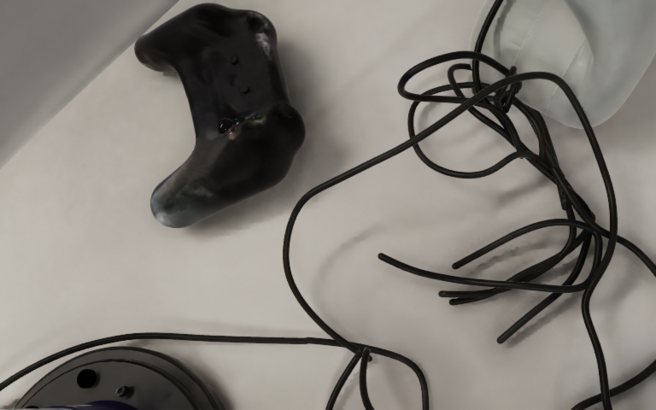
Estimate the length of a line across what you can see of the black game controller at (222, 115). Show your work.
Actual size ≈ 13.5 cm
Edges: (211, 2), (231, 205)
Size in the image = √((231 - 211)² + (205 - 2)²) = 204 px
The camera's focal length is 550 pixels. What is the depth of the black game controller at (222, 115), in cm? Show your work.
Distance = focal length · actual size / size in the image = 550 · 13.5 / 204 = 36.4 cm
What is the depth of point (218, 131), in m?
0.337
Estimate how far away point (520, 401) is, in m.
0.305
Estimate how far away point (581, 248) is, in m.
0.310
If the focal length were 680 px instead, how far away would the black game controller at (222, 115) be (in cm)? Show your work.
Distance = focal length · actual size / size in the image = 680 · 13.5 / 204 = 45.0 cm
